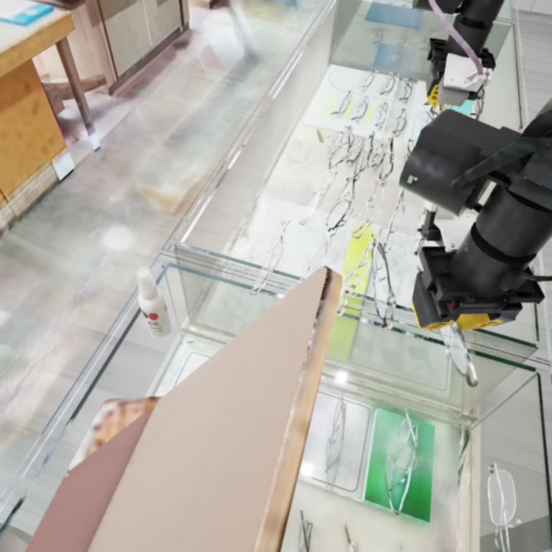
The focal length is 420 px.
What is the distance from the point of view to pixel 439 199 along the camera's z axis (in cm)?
35.6

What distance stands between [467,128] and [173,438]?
13.26 inches

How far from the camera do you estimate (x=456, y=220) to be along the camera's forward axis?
45.3 centimetres

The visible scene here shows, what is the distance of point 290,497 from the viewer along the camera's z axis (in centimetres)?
17.6

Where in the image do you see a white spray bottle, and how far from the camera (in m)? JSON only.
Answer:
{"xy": [153, 313], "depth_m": 0.480}

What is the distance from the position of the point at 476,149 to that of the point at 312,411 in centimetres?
24.2

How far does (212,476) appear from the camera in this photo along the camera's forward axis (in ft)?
0.76

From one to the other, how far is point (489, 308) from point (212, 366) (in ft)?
0.85

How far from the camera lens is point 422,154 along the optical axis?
0.35 metres

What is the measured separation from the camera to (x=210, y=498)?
8.60 inches

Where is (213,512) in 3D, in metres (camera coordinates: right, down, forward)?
(-0.031, 0.116, 0.207)

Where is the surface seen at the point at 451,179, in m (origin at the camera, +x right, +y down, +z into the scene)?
(0.141, -0.078, 0.340)

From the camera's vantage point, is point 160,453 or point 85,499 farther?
point 85,499

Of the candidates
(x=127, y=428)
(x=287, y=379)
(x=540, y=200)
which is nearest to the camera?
(x=287, y=379)

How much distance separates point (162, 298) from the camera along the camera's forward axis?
478 millimetres

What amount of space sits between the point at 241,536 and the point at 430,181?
29.3 cm

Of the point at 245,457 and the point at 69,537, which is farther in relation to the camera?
the point at 69,537

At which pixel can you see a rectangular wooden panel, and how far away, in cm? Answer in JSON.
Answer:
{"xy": [147, 489], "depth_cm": 32.2}

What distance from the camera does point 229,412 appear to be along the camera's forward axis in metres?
0.26
